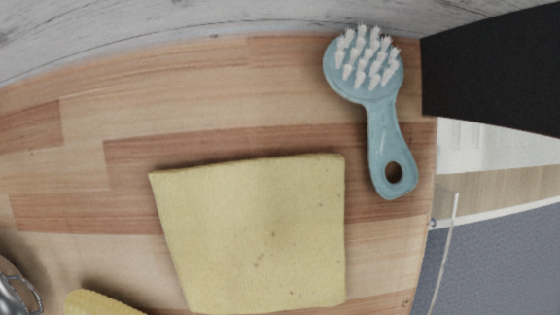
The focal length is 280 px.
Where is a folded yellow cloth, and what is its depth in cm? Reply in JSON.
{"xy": [281, 214], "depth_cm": 15.6}
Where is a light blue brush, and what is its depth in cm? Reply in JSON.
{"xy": [367, 75], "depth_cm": 12.9}
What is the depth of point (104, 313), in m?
0.147
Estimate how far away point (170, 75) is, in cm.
13.8
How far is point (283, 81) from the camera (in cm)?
14.4
